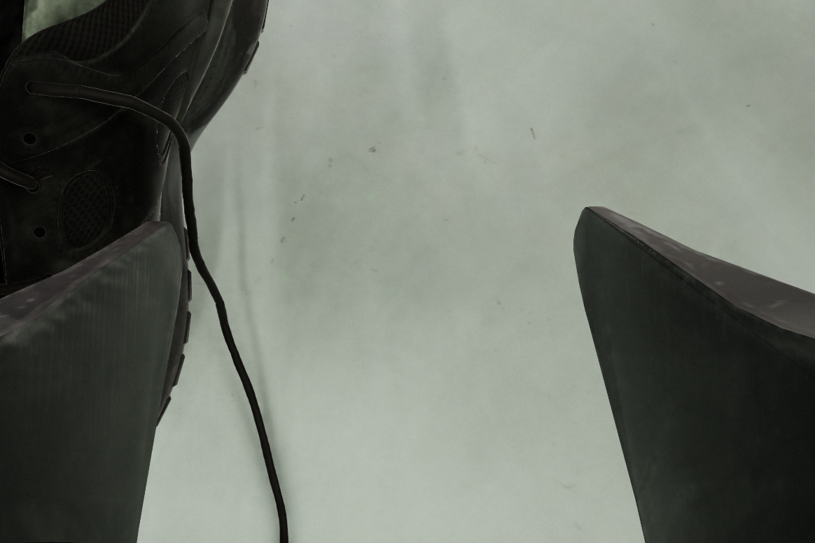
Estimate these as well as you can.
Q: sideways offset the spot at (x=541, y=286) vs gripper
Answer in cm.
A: 10.0cm right.
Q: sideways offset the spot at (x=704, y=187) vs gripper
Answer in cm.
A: 21.3cm right.
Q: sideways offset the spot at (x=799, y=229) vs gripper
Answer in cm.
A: 26.4cm right.
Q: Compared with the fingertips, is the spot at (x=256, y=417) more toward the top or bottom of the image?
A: Bottom.
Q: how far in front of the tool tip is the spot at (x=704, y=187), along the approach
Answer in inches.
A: About 6.9in.
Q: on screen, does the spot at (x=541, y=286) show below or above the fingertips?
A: Below.
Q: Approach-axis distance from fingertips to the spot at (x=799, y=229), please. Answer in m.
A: About 0.143m.
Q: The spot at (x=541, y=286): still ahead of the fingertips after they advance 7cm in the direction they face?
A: Yep.
